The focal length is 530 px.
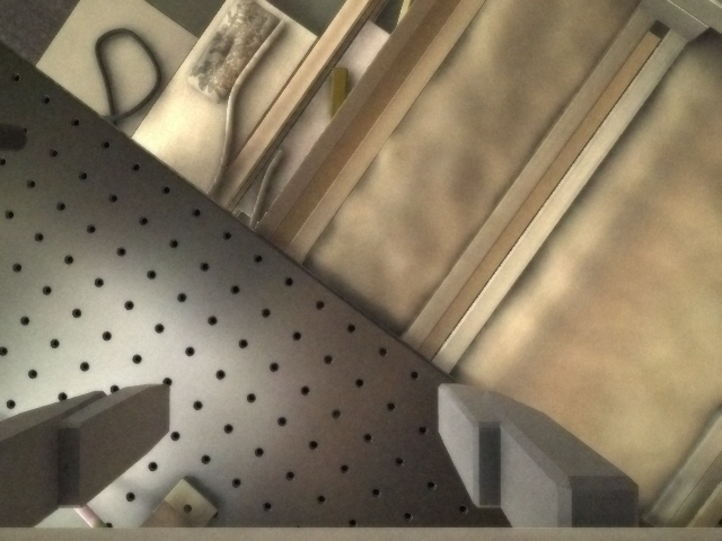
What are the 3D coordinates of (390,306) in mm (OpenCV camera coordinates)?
(20, 24, 361)

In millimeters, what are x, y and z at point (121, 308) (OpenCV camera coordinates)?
(-159, 25, 353)

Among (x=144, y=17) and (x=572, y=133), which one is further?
(x=144, y=17)

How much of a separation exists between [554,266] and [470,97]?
0.415 ft

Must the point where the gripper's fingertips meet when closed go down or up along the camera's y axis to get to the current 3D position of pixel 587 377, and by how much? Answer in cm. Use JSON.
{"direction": "down", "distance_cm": 3.0}

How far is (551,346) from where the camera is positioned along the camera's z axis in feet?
1.165

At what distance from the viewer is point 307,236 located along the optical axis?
0.360 metres

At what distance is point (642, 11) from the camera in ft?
1.145

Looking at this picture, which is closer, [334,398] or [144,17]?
[334,398]

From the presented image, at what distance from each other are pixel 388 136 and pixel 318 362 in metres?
0.157

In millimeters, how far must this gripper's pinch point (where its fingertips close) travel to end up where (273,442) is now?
206

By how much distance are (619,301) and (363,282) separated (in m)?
0.170

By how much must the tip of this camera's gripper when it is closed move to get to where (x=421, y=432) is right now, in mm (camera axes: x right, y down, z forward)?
(57, 65, 190)

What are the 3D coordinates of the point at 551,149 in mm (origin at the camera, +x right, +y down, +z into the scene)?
(126, -80, 352)

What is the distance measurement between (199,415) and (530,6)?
1.145 ft

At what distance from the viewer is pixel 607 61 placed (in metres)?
0.350

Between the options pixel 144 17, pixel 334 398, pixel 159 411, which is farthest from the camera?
pixel 144 17

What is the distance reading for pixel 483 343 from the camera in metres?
0.357

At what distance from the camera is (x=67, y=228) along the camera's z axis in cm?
35.4

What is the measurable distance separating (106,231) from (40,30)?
1107 mm

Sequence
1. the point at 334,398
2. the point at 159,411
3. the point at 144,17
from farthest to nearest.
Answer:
the point at 144,17, the point at 334,398, the point at 159,411

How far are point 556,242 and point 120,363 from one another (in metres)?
0.301

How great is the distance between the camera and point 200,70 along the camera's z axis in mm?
633

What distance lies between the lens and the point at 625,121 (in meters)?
0.350

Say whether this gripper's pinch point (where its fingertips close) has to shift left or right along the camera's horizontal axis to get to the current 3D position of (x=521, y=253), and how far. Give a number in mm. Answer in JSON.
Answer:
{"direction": "right", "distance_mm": 124}

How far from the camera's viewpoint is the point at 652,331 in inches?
13.89

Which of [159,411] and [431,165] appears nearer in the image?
[159,411]
